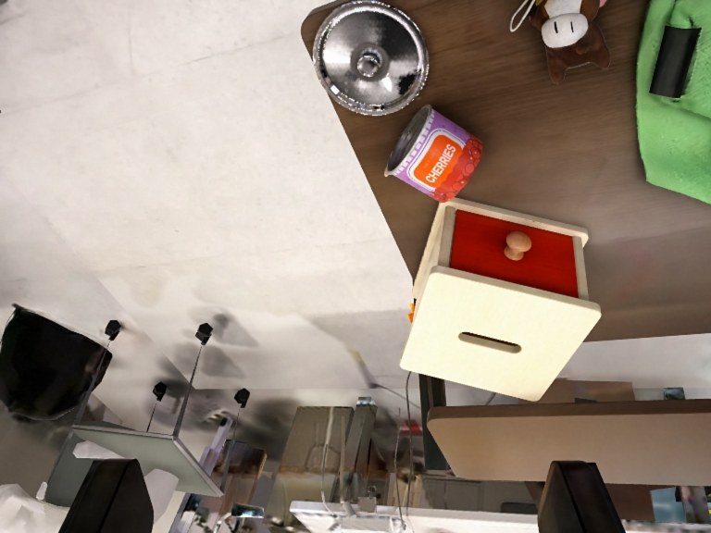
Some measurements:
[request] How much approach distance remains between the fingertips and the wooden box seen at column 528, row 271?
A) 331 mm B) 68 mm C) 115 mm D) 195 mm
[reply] A) 331 mm
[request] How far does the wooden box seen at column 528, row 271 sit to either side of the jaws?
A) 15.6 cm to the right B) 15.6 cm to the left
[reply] A) 15.6 cm to the right
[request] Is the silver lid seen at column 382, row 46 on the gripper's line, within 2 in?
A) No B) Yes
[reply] B) Yes
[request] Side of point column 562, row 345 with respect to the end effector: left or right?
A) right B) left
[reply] A) right
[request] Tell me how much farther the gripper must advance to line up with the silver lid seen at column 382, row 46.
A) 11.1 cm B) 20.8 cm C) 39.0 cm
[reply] C) 39.0 cm
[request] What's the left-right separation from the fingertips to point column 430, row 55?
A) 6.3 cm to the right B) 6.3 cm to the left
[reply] A) 6.3 cm to the right
